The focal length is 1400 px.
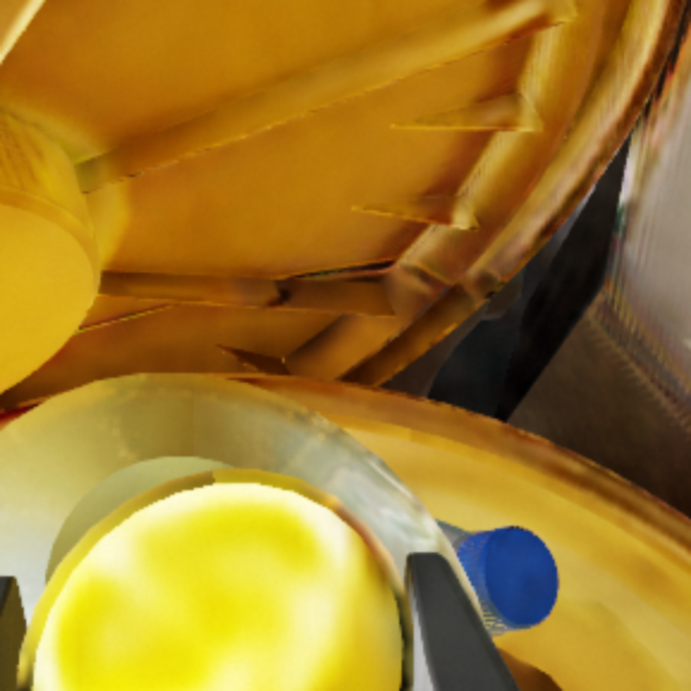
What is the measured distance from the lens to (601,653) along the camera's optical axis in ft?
1.701

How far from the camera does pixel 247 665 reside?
10.9 centimetres

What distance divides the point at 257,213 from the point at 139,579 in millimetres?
309

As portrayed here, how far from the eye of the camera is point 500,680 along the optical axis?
0.102 m

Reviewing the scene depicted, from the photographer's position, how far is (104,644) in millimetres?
108

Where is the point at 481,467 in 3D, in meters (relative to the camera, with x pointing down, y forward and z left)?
(0.036, 0.417, -0.040)

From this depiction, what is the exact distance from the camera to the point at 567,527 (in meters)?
0.431

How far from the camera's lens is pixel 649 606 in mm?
447

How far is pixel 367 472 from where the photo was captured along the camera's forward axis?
0.565ft

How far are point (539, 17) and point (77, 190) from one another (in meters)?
0.123

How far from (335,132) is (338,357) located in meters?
0.130

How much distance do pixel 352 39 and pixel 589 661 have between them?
0.927 ft

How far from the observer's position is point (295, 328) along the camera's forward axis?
1.626 ft

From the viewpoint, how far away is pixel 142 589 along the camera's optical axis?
0.359 ft

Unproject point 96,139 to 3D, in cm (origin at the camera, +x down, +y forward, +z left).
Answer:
(-5.1, 34.9, 6.2)

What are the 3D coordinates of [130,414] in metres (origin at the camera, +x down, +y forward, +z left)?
(0.008, 0.161, 0.025)

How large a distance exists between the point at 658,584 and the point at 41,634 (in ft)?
1.129
